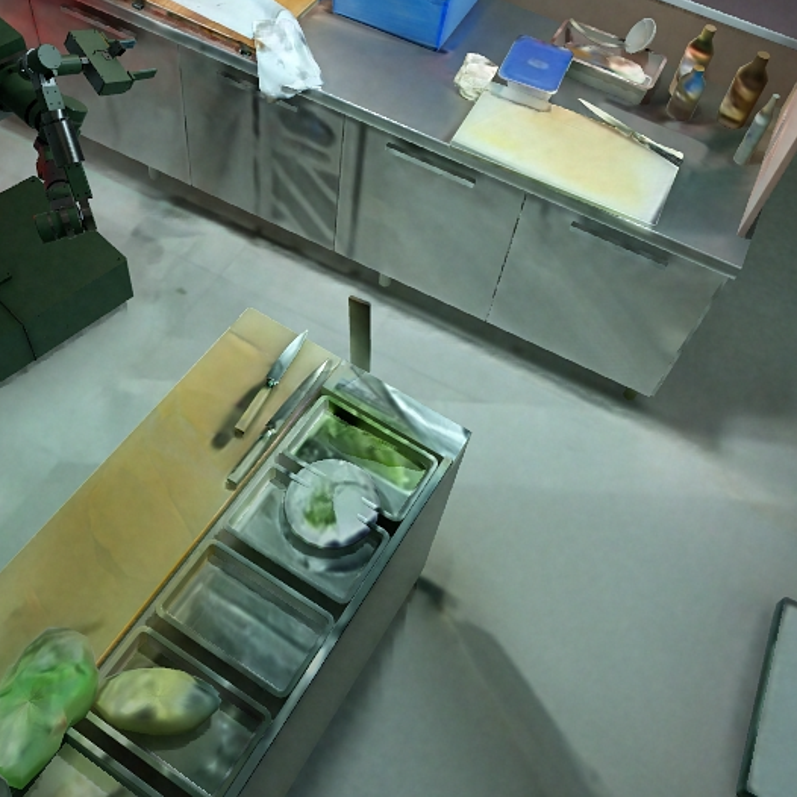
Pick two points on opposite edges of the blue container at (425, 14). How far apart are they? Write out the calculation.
Real size: about 46.7 cm
Edges: (333, 0), (475, 1)
Size in pixels = sqrt((475 - 333)^2 + (1 - 0)^2) = 142 px
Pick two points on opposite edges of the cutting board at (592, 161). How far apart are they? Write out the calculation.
Real size: about 60.7 cm
Edges: (469, 113), (669, 192)
Size in pixels = sqrt((669 - 469)^2 + (192 - 113)^2) = 215 px
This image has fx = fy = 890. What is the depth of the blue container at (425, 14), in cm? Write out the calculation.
Depth = focal length * real size / size in pixels = 890 * 46.7 / 142 = 292.7 cm
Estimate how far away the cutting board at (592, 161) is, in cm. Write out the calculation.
Depth = focal length * real size / size in pixels = 890 * 60.7 / 215 = 251.3 cm
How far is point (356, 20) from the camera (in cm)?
281.7
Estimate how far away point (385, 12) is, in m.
2.743
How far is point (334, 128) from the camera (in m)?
2.732
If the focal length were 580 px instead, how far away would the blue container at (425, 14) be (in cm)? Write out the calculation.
Depth = focal length * real size / size in pixels = 580 * 46.7 / 142 = 190.7 cm
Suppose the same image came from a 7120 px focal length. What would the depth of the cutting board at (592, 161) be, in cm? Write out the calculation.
Depth = focal length * real size / size in pixels = 7120 * 60.7 / 215 = 2010.2 cm
